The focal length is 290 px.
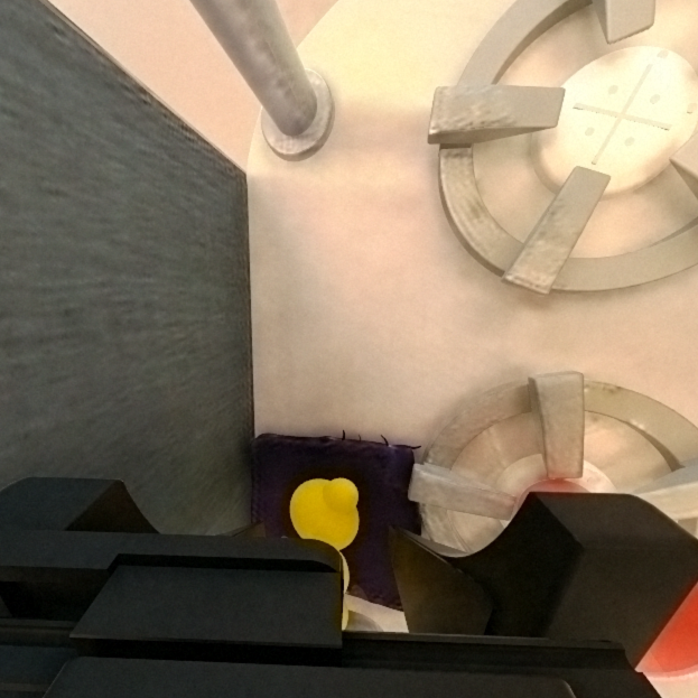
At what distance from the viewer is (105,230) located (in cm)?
9.4

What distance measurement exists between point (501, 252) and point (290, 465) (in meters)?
0.163

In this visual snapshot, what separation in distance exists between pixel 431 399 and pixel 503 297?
6.3 cm

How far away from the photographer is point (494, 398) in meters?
0.147

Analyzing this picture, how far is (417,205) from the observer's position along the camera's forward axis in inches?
6.18

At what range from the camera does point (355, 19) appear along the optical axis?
15.7 centimetres

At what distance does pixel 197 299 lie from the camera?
0.136 meters

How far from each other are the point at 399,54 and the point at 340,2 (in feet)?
0.138

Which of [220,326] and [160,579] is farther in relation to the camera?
[220,326]

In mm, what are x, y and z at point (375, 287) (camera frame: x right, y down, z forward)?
(12, -32, 164)

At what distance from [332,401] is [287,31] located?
0.166m

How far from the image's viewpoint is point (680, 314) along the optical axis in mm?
139

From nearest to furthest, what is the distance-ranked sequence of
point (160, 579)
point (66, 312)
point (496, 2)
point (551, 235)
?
point (160, 579), point (66, 312), point (551, 235), point (496, 2)

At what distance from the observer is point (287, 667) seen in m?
0.024

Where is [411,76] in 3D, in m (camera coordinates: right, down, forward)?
(0.028, -0.130, 0.154)

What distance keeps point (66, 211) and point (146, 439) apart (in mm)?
83

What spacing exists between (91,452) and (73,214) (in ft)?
0.252

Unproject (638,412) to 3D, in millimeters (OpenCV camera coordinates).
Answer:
(125, 30, 136)

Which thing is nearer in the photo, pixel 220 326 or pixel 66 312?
pixel 66 312

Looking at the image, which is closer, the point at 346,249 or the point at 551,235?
the point at 551,235

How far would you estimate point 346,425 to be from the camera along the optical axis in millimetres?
173

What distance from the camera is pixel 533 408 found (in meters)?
0.136

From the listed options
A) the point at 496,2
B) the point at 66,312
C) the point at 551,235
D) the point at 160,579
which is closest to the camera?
the point at 160,579
